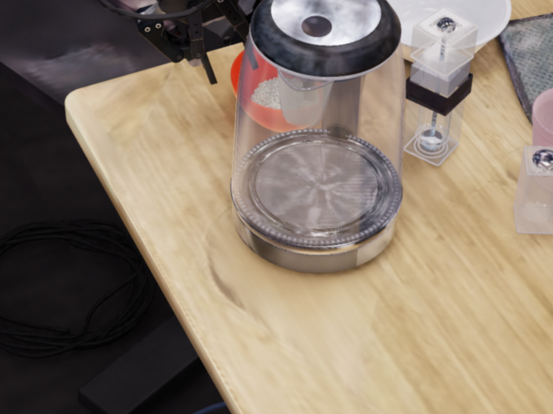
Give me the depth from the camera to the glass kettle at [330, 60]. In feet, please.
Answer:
4
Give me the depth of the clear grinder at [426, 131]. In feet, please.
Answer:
5
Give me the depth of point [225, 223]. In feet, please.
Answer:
5
